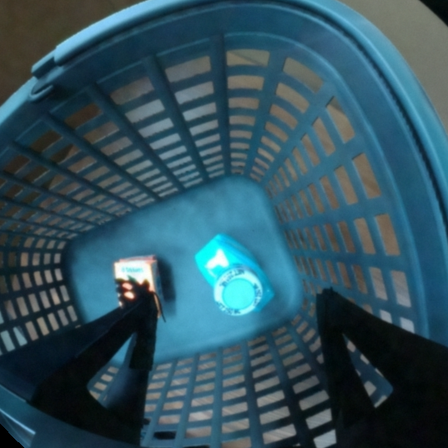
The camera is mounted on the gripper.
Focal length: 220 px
(1) Which is nearer to the fingers' tips: the surface at <273, 204> or the surface at <359, 357>?
Solution: The fingertips lie closer to one of the surface at <273, 204> and the surface at <359, 357>: the surface at <359, 357>.
(2) how much to nudge the hand left or right for the surface at <239, 34>
Measure in centimeters.
Solution: The left/right displacement of the surface at <239, 34> relative to the tool tip is 0.3 centimeters right.
(3) Project the fingertip-to-surface at <239, 34> vector onto the approach axis: how long is it (centimeters)?
Solution: The gripper's remaining advance to be level with the surface at <239, 34> is 5.0 centimeters.
(4) Work out whether, in its camera frame, the gripper shifts up or down to point straight at the surface at <239, 34>.
Solution: In the camera picture, the vertical way to aim at the surface at <239, 34> is up.
